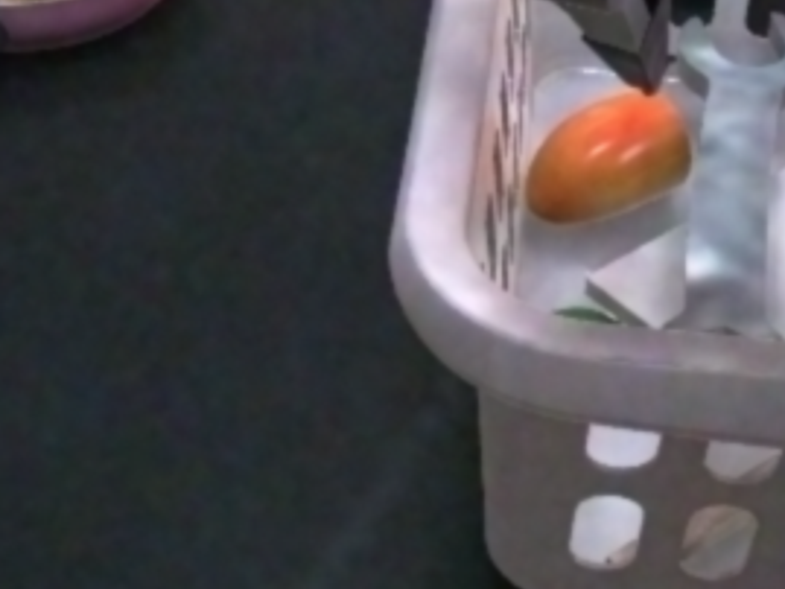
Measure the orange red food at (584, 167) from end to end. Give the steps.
True size ≈ 5.0 cm
Edges: (525, 193), (682, 126)
Apparent size = √((682 − 525)² + (193 − 126)²) = 171 px
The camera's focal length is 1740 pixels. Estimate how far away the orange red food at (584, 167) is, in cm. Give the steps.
Distance = focal length × true size / apparent size = 1740 × 5.0 / 171 = 50.9 cm
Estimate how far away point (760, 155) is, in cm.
49.8
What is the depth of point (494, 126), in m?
0.412
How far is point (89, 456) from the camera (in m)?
0.443
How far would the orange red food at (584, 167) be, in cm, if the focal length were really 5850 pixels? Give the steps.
Distance = focal length × true size / apparent size = 5850 × 5.0 / 171 = 171.1 cm
